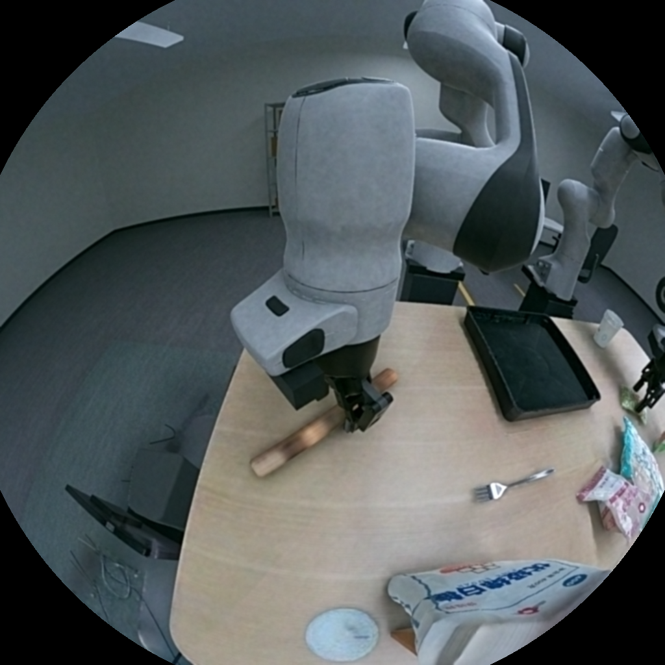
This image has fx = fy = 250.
**Is the black tray near (512, 350) set back farther from the camera than the wooden rolling pin near (288, 448)? True or false?**
true

**What's the camera's distance to the round disc near (332, 619)? (in inches)**
5.6 inches

**What is the direct line distance between the black tray near (512, 350) and the silver fork near (497, 491)? (in inches)**
12.3 inches

**depth of the silver fork near (497, 491)
(in inches)**
9.6 inches

